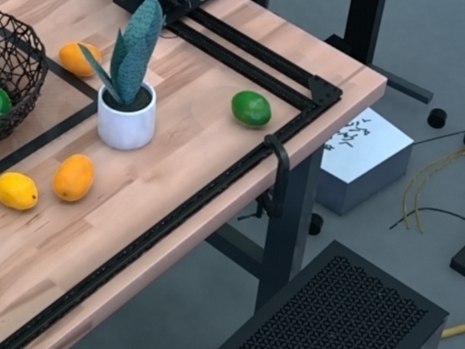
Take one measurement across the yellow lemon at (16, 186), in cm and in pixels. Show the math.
Physical size: about 5.4 cm
Opposite edges: (16, 173), (16, 208)
Apparent size = 208 - 173 = 35 px
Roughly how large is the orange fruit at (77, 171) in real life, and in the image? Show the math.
Physical size: about 7.7 cm
Opposite edges: (61, 198), (87, 157)
Apparent size = sqrt((87 - 61)^2 + (198 - 157)^2) = 49 px
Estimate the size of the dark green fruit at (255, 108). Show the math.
Physical size: about 6.7 cm
Opposite edges: (231, 108), (270, 108)
Apparent size = 270 - 231 = 39 px
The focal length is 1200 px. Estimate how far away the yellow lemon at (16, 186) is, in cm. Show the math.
Distance from the camera = focal length * physical size / apparent size = 1200 * 5.4 / 35 = 185.1 cm
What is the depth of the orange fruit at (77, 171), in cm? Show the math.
Distance from the camera = focal length * physical size / apparent size = 1200 * 7.7 / 49 = 188.6 cm
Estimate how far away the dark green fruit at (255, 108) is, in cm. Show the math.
Distance from the camera = focal length * physical size / apparent size = 1200 * 6.7 / 39 = 206.2 cm
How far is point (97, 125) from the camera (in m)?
2.004
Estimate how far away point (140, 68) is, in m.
1.870
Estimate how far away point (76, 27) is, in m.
2.196
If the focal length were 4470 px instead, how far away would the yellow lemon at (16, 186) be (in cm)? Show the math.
Distance from the camera = focal length * physical size / apparent size = 4470 * 5.4 / 35 = 689.7 cm
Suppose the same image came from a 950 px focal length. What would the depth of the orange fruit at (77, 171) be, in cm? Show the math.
Distance from the camera = focal length * physical size / apparent size = 950 * 7.7 / 49 = 149.3 cm
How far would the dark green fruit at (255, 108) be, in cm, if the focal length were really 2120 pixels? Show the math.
Distance from the camera = focal length * physical size / apparent size = 2120 * 6.7 / 39 = 364.2 cm
